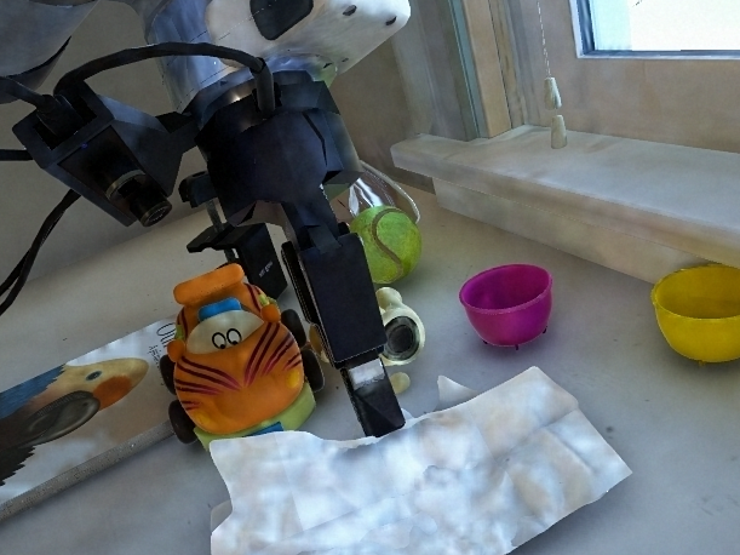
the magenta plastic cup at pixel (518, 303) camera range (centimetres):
45.2
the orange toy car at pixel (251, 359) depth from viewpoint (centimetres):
39.4
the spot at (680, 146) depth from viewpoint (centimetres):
45.1
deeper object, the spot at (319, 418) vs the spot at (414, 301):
spot at (414, 301)
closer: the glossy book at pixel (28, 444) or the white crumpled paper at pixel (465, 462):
white crumpled paper
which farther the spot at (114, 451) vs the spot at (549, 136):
spot at (549, 136)
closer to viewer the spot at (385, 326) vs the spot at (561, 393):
spot at (561, 393)
